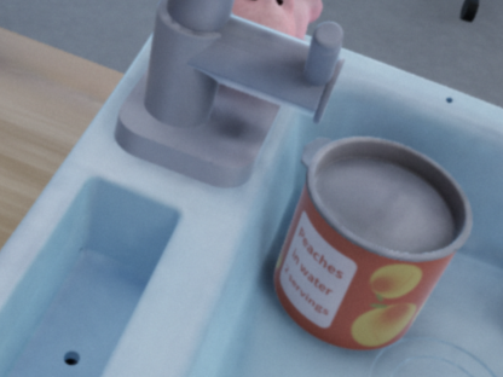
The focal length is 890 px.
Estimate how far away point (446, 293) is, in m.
0.389
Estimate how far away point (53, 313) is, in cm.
30.8
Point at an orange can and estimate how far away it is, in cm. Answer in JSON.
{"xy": [358, 284], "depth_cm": 32.4}
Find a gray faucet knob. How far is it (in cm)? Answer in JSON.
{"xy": [324, 44], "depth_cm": 26.3}
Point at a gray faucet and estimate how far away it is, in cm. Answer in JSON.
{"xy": [194, 125], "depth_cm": 32.0}
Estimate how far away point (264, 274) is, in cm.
36.3
